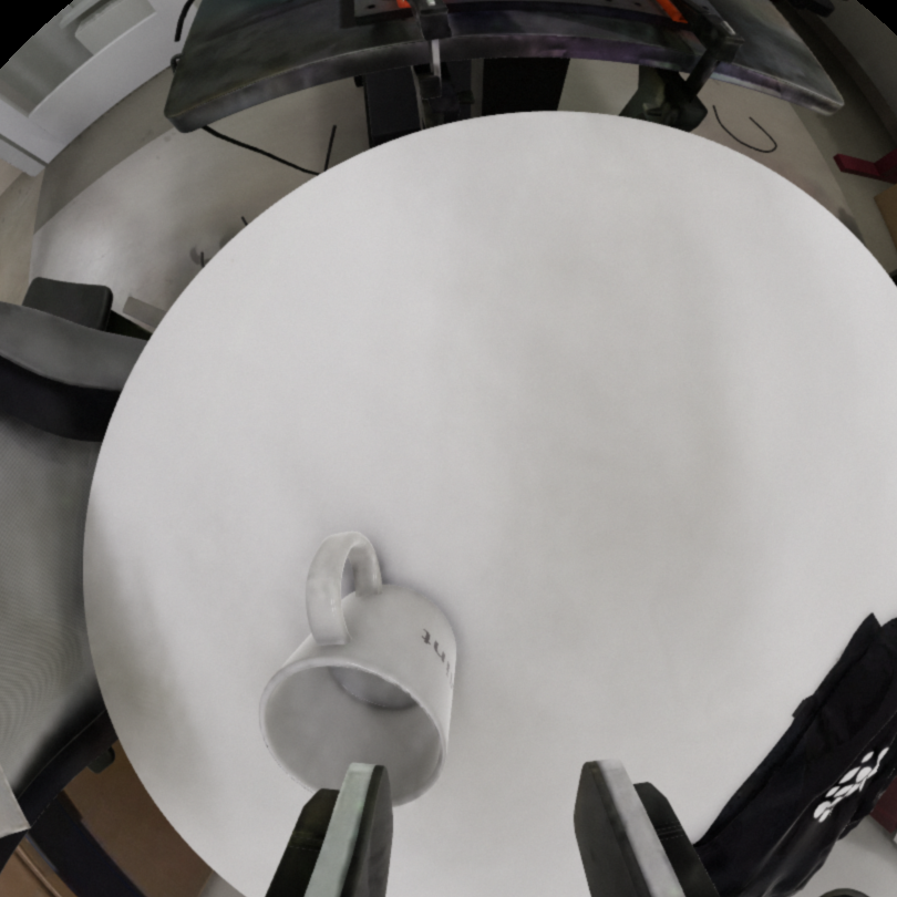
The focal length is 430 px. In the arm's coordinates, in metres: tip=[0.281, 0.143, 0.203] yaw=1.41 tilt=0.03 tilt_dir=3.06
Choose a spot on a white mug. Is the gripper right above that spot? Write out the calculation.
White mug: pixel (364, 690)
Going straight down, the gripper lands at: (472, 572)
Error right in the image ≈ -0.065 m
Error up in the image ≈ -0.077 m
Image right, in the arm's axes = (cos(yaw), sin(yaw)) = (cos(1.41), sin(1.41)) = (0.160, 0.987)
Image up, in the arm's axes = (-sin(yaw), cos(yaw)) = (-0.987, 0.160)
Move = error right × image right + error up × image up = -0.065 × (0.160, 0.987) + (-0.077) × (-0.987, 0.160) = (0.066, -0.076) m
Goal = tip + move = (0.281, 0.143) + (0.066, -0.076) = (0.347, 0.067) m
Distance to move = √(0.066² + (-0.076)²) = 0.101 m
Lined up (within 0.02 m)? 0.101 ≥ 0.02, so no
